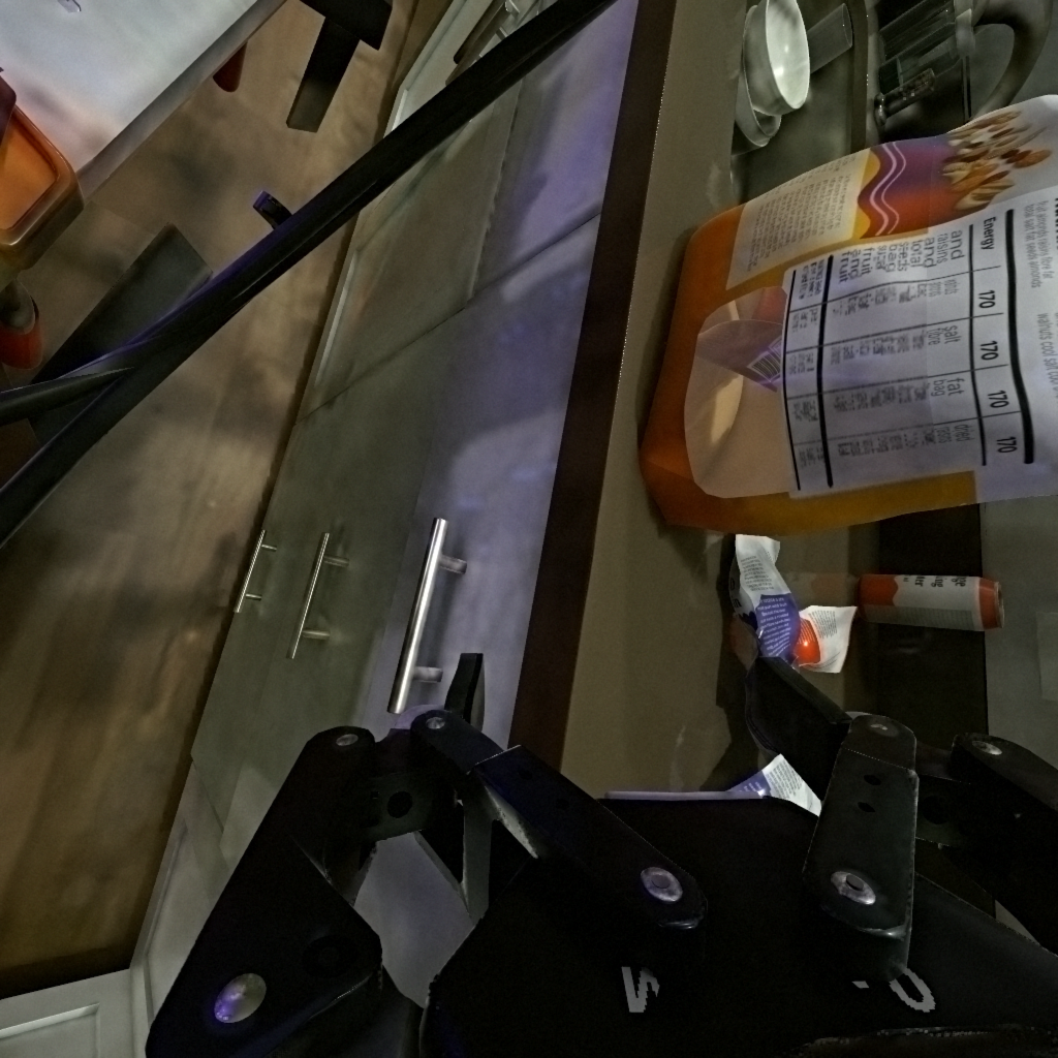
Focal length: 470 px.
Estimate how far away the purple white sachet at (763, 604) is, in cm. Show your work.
True size ≈ 4.2 cm
Edges: (735, 612), (793, 596)
Size in the image = √((793 − 735)² + (612 − 596)²) = 60 px
Depth = focal length × true size ÷ size in the image = 470 × 4.2 ÷ 60 = 32.9 cm
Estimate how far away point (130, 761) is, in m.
0.804
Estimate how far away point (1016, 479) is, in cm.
16.1
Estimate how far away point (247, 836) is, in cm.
49.6
